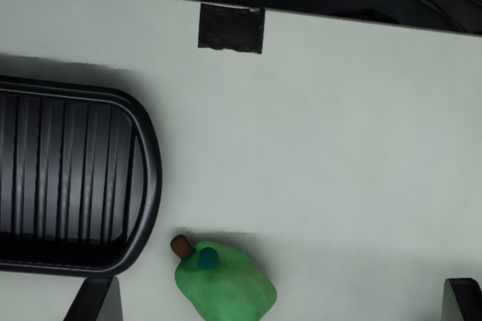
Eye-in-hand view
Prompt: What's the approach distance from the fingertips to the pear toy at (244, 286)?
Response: 30.9 centimetres

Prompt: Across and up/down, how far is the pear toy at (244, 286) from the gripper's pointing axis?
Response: left: 3.4 centimetres and down: 20.4 centimetres

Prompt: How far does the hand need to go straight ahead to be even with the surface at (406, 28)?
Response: 39.3 centimetres

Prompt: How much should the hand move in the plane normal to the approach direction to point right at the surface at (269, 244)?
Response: left: 1.6 centimetres and down: 19.9 centimetres

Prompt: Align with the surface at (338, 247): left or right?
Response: right

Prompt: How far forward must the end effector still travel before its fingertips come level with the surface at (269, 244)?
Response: 36.3 centimetres

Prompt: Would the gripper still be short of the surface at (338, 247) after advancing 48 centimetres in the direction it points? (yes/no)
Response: no

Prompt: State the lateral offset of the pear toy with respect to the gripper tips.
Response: left: 3.4 centimetres

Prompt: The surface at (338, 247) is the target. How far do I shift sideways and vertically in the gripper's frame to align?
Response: right: 4.4 centimetres and down: 20.5 centimetres

